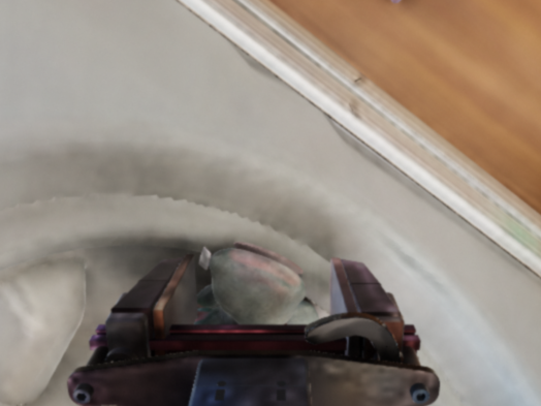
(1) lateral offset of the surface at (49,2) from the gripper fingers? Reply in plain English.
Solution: Close to 6.9 centimeters to the left.
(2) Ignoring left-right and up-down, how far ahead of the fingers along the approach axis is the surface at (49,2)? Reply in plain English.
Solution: 0.6 centimeters along the approach axis.
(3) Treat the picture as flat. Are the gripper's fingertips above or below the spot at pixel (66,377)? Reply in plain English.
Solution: In the picture, the gripper's fingertips are above the spot at pixel (66,377).
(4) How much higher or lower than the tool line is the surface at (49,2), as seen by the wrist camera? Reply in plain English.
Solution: 9.9 centimeters up relative to the gripper axis.
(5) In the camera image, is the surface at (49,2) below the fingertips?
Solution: No.
